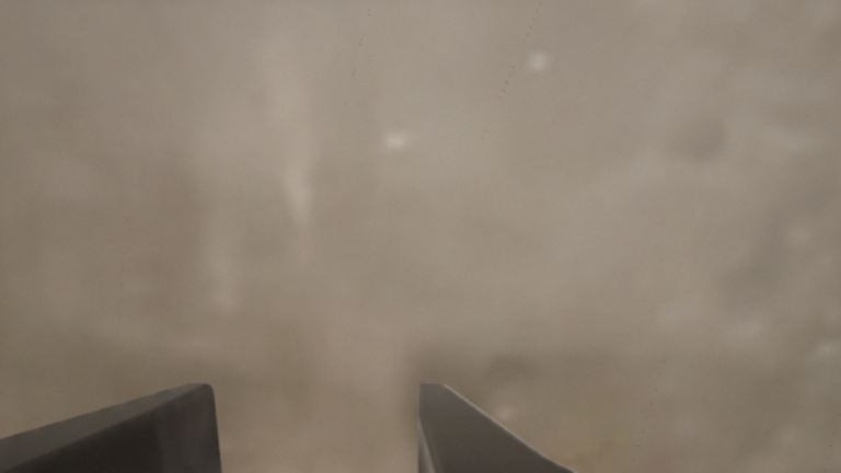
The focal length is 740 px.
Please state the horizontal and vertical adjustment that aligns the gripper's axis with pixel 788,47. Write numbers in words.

six centimetres to the right / four centimetres up

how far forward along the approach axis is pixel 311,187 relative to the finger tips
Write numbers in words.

four centimetres

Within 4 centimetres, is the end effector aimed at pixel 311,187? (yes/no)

yes

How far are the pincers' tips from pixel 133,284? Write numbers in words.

six centimetres

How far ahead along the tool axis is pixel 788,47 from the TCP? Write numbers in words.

four centimetres

